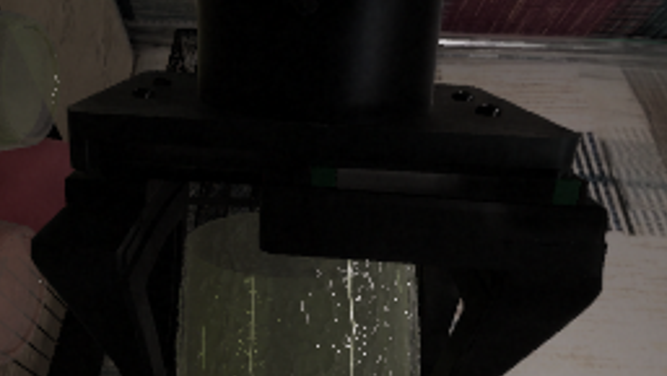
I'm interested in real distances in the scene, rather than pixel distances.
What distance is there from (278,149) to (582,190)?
2.31 inches

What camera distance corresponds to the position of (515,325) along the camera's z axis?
0.121 m

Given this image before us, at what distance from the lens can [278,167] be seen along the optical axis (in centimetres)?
10.7

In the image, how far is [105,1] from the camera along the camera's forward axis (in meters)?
0.607

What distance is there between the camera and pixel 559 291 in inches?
4.48

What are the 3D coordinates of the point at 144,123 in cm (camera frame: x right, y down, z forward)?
(-3.8, -1.3, 9.4)

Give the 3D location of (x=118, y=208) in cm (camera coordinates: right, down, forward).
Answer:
(-5.4, 0.5, 11.9)

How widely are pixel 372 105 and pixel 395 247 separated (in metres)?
0.029

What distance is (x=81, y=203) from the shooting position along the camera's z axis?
0.119 metres

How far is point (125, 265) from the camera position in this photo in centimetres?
10.6

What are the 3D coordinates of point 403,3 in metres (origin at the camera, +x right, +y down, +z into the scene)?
(0.012, -0.036, 0.099)

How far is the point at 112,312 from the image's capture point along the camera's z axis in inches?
4.44

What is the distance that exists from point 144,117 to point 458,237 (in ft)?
0.216

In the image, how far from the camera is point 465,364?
0.131 metres

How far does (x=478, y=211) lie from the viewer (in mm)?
106

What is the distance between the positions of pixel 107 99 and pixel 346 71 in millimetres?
53

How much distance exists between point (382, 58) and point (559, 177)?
41 millimetres
